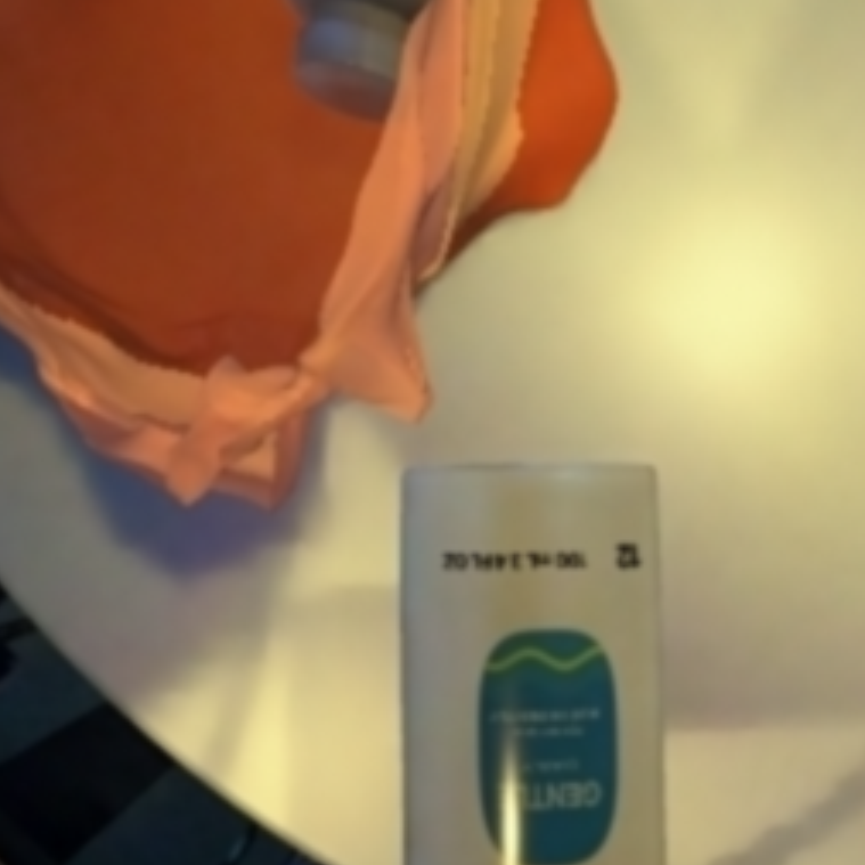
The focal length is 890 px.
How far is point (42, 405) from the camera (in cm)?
30.2
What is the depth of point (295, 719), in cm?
31.0
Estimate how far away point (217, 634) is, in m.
0.31
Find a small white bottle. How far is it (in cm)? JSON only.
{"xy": [576, 798], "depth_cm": 14.2}
